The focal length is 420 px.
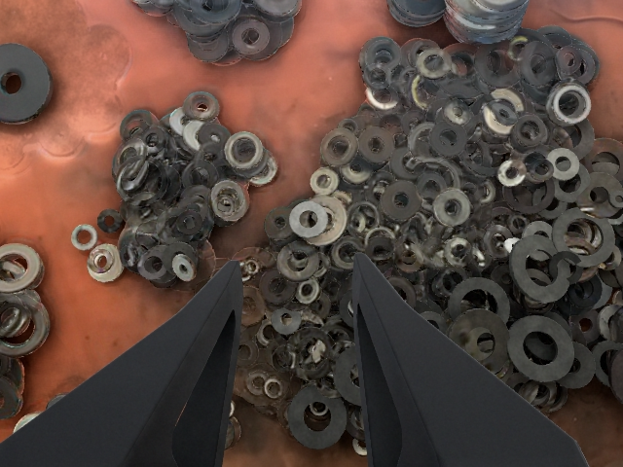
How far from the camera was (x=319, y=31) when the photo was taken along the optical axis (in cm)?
19.9

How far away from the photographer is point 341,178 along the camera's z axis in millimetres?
188

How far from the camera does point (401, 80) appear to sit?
0.191 metres

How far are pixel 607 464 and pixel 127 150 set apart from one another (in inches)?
10.00

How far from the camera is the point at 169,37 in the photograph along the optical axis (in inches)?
7.81

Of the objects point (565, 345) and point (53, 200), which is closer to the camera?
point (565, 345)

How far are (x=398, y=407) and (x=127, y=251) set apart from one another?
0.149 m

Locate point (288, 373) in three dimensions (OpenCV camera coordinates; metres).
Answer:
(-0.010, 0.060, 0.182)

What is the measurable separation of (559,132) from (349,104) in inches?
3.75

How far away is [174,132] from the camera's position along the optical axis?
0.615 feet

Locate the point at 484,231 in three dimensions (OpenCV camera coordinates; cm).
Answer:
(7.6, -0.1, 18.4)

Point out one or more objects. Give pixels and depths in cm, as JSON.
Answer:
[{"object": "dark metal washer", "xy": [158, 198], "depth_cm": 18.1}]

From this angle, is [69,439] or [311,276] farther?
[311,276]

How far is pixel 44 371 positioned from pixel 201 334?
145 millimetres

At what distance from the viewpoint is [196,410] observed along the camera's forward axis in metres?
0.107

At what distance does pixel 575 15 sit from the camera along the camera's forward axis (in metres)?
0.199

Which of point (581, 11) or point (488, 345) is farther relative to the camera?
point (581, 11)

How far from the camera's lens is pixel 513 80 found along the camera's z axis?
7.44 inches
